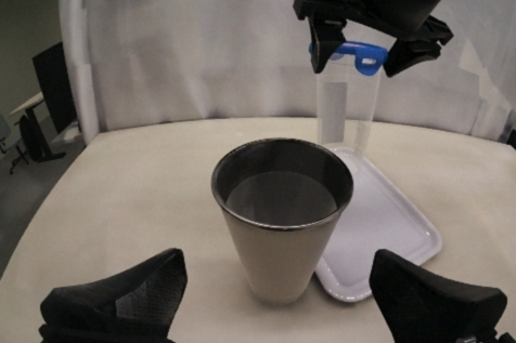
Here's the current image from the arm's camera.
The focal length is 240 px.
Operator: lateral delta fingertips to the blue lid at (382, 54)
In mm, please. Answer in a sentence.
Robot: Relative to the jaws, the side-to-side position of the blue lid at (382, 54) is 109 mm to the right.
Operator: How far into the scene is the blue lid at (382, 54), counting from the camera? In mm, please. Answer in a sentence.
Robot: The z-distance from the camera to the blue lid at (382, 54) is 194 mm.
Operator: From the camera's perspective on the wrist, up or down to point at the silver metal cup at (273, 235)? Answer in a sentence.
Robot: In this camera frame, the fingers aim at the silver metal cup at (273, 235) once they move up.
Operator: How far forward until the jaws are level with the silver metal cup at (273, 235)? In mm, please. Answer in a sentence.
Robot: For the fingertips to be even with the silver metal cup at (273, 235), the arm must advance 12 mm.
Operator: To point the jaws dead-on at the point at (262, 148), how much should they move horizontally and vertically in the end effector's frame? In mm, please. Answer in a sentence.
Robot: Getting the TCP in line with the point at (262, 148) takes 10 mm to the left and 52 mm up.
Operator: Along the approach axis only, how far from the fingertips to the point at (499, 232)? In mm, please. Answer in a sentence.
Robot: Along where the gripper points, the separation between its tips and the point at (499, 232) is 151 mm.
